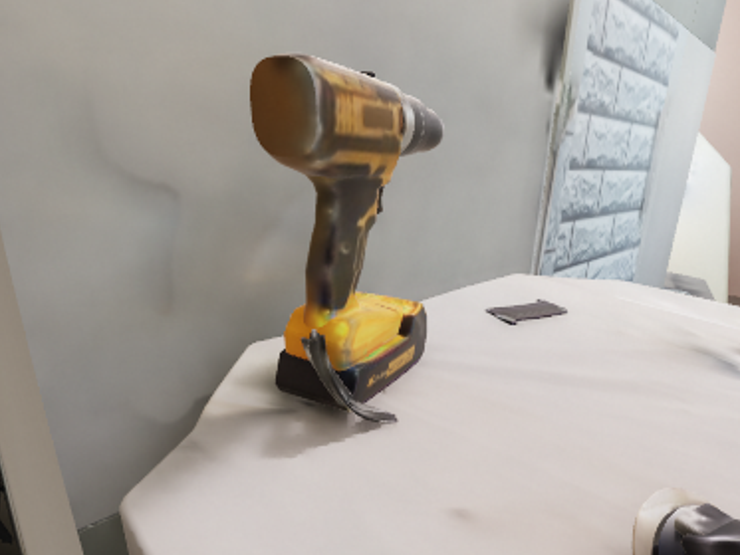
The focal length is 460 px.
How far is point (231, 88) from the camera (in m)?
0.36
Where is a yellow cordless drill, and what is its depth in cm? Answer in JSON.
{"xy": [320, 141], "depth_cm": 25.4}
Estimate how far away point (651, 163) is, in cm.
108.3
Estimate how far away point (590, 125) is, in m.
0.81
